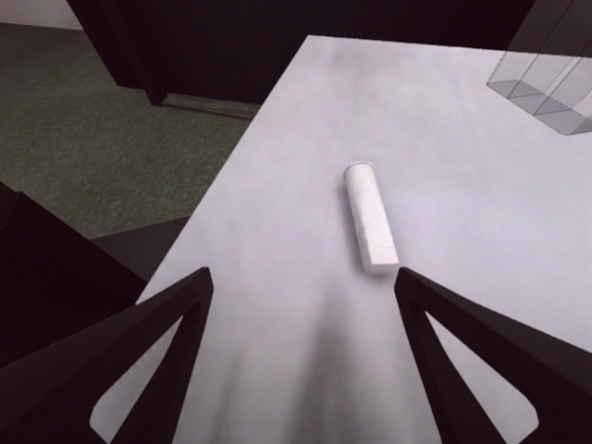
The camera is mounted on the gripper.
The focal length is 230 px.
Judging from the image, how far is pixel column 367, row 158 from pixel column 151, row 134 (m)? 1.451 m
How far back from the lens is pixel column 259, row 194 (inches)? 7.9 in
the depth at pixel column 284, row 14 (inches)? 40.5 in
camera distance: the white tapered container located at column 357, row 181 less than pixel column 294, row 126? yes
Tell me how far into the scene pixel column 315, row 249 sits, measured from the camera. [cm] 16.9 cm
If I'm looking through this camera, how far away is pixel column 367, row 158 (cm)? 22.8 cm
